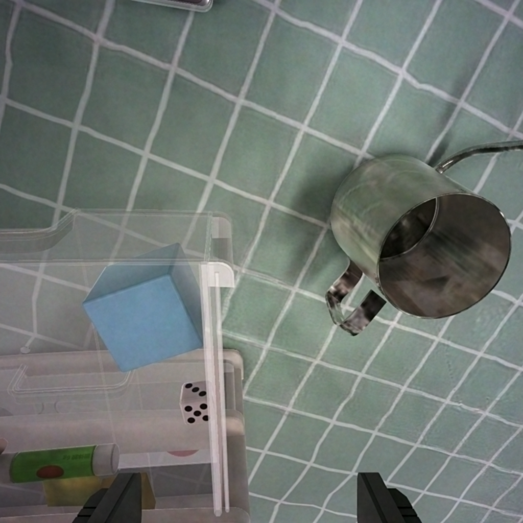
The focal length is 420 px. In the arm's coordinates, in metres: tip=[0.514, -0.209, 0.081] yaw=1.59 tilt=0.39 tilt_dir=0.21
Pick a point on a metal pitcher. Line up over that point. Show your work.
Metal pitcher: at (419, 259)
Spot straight below the gripper: (238, 302)
Offset right in the picture ≈ 0.113 m
Offset up in the picture ≈ 0.035 m
Picture right, in the arm's axes = (cos(yaw), sin(yaw)) = (cos(1.59), sin(1.59)) = (-0.019, 1.000)
Picture up, in the arm's axes = (-sin(yaw), cos(yaw)) = (-1.000, -0.019)
Move = offset right × picture right + offset up × picture up = 0.113 × (-0.019, 1.000) + 0.035 × (-1.000, -0.019) = (-0.037, 0.112) m
Goal = tip + move = (0.514, -0.209) + (-0.037, 0.112) = (0.477, -0.097) m
Length of the move = √((-0.037)² + 0.112²) = 0.118 m
Already lined up (within 0.02 m)? 0.118 ≥ 0.02, so no
